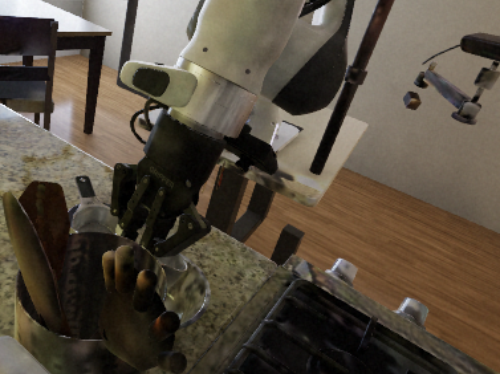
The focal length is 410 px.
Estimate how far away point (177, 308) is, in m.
0.545
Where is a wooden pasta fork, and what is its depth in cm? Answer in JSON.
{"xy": [153, 329], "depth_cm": 19.9}
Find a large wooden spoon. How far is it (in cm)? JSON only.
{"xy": [32, 276], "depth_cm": 26.0}
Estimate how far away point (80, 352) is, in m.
0.277
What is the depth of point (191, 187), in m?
0.403
